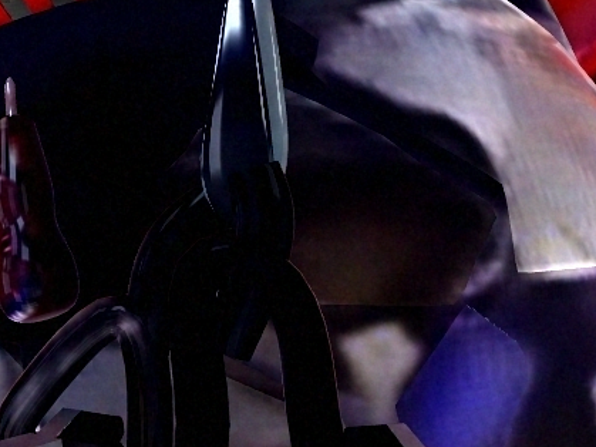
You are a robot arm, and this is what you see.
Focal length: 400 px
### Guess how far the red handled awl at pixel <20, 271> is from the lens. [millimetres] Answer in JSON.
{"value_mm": 94}

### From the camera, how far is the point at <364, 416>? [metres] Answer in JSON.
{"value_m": 0.163}

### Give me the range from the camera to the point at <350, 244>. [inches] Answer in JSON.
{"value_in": 6.2}

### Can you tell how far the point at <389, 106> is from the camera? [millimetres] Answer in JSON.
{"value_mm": 151}

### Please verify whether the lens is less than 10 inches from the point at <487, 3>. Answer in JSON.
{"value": true}

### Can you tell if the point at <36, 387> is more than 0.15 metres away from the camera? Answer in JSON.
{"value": false}

